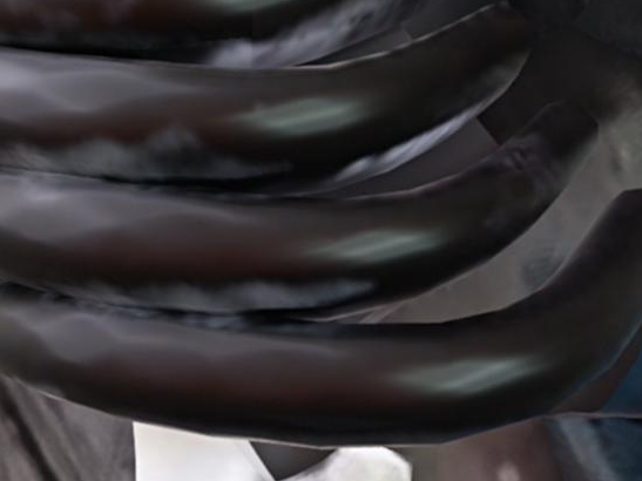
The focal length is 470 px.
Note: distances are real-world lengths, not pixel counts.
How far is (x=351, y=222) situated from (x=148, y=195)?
3.3 cm

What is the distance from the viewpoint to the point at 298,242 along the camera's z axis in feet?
0.246

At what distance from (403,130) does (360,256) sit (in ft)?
0.099

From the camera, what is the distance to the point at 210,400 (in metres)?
0.069

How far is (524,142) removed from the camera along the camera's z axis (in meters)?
0.106

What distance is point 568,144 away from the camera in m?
0.112

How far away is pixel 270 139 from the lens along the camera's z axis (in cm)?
8.0

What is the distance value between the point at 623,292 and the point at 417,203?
4.4 centimetres

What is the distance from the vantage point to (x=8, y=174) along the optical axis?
3.20 inches

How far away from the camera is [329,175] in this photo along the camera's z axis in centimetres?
8.8

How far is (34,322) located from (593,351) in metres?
0.095

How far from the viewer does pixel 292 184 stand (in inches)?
3.41

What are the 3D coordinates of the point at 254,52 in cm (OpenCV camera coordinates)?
(-1.3, -3.4, 9.0)

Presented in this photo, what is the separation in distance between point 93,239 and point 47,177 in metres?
0.016

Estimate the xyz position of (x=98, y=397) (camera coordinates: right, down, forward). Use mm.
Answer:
(-37, 26, 72)

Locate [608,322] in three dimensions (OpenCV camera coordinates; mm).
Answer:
(50, 15, 83)

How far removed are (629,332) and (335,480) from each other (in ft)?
0.269

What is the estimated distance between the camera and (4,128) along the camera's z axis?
77 mm
